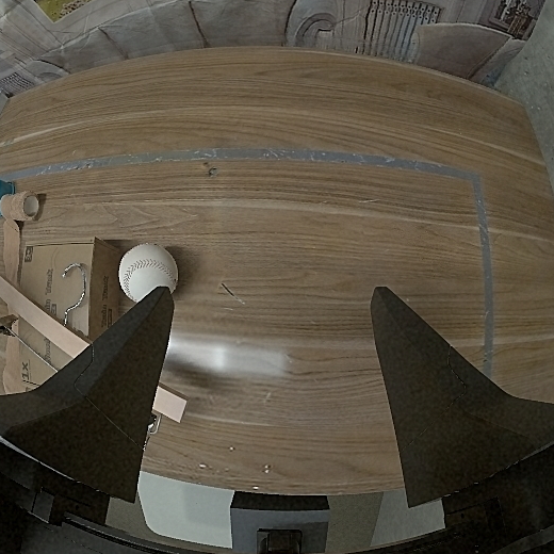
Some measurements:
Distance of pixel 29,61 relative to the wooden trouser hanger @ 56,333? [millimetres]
623
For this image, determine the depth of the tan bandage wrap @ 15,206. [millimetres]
337
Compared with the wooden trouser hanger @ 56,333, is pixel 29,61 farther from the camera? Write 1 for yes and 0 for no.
1
